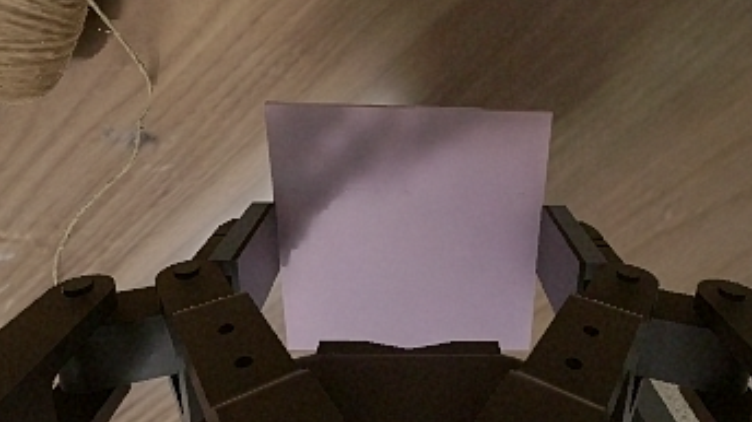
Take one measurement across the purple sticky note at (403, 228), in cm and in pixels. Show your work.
Actual size ≈ 7.6 cm
Opposite edges: (278, 225), (539, 233)
Apparent size = √((539 - 278)² + (233 - 225)²) = 261 px
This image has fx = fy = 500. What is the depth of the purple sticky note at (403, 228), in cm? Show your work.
Depth = focal length × actual size / apparent size = 500 × 7.6 / 261 = 14.6 cm
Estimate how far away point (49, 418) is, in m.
0.079
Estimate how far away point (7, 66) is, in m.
0.164
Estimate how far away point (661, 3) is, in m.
0.212
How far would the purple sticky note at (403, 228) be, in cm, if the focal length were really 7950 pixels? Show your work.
Depth = focal length × actual size / apparent size = 7950 × 7.6 / 261 = 231.5 cm
